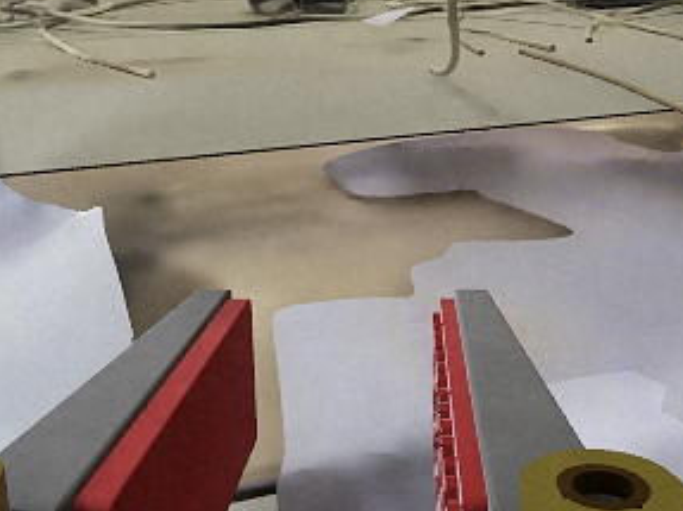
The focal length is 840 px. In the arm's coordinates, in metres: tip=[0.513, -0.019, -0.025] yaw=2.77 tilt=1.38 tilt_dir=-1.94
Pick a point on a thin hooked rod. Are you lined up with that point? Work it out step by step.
Thin hooked rod: at (443, 72)
Spot straight below the gripper: (348, 488)
Offset right in the picture: about 0.022 m
Offset up in the picture: about 0.278 m
Picture right, in the arm's axes = (cos(yaw), sin(yaw)) = (cos(2.77), sin(2.77)) = (-0.932, 0.363)
Picture up, in the arm's axes = (-sin(yaw), cos(yaw)) = (-0.363, -0.932)
Move = offset right * picture right + offset up * picture up = 0.022 * (-0.932, 0.363) + 0.278 * (-0.363, -0.932) = (-0.121, -0.251) m
Goal = tip + move = (0.513, -0.019) + (-0.121, -0.251) = (0.392, -0.270) m
Length of the move = sqrt((-0.121)^2 + (-0.251)^2) = 0.279 m
Lined up (within 0.02 m)? 0.279 >= 0.02, so no
